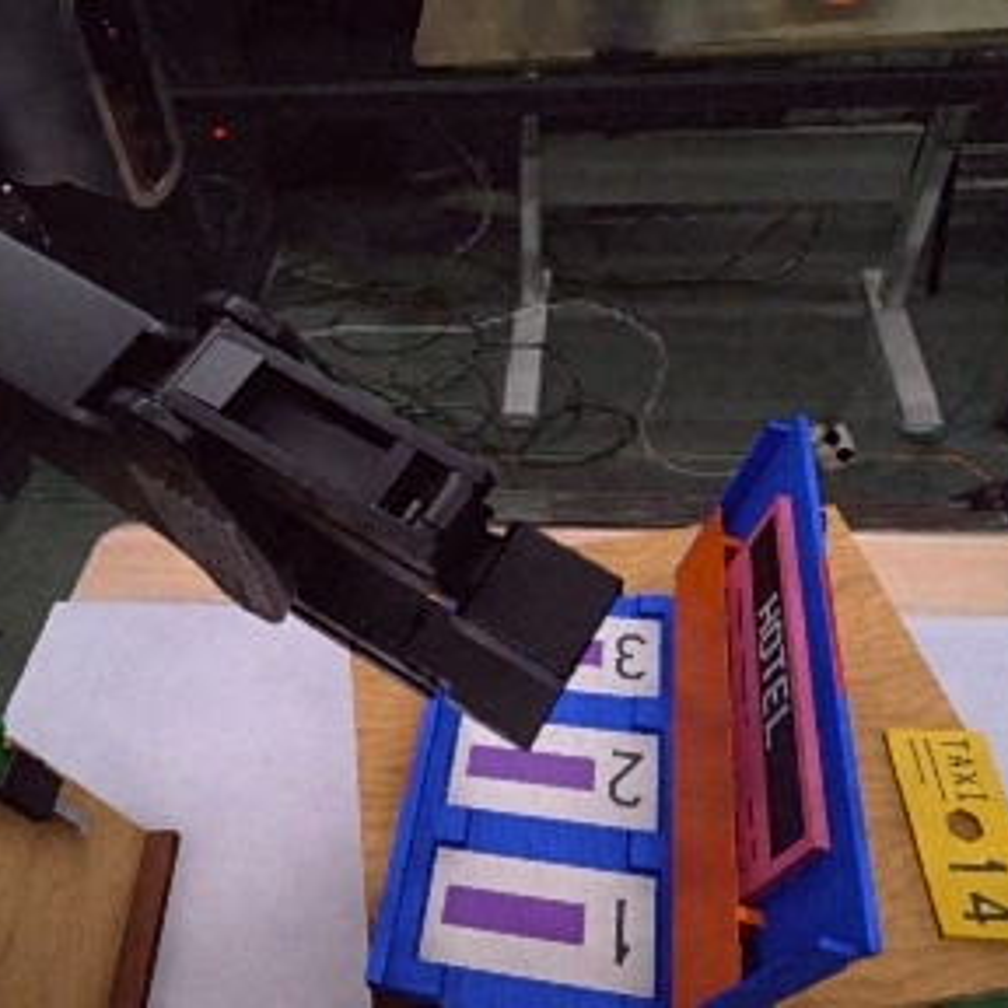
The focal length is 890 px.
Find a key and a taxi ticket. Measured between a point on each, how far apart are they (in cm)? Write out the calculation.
Key: at (40, 799), depth ≈ 46.9 cm
Taxi ticket: at (971, 883), depth ≈ 30.5 cm
Offset in the image plane ≈ 39.6 cm
Depth offset = 46.9 - 30.5 = 16.4 cm
Distance = √(offset in the image plane² + depth offset²) = √(39.6² + 16.4²) = 42.9 cm
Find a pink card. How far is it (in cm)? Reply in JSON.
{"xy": [785, 729], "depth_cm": 25.1}
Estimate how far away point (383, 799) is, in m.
0.350
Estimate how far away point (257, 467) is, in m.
0.130
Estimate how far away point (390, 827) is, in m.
0.342
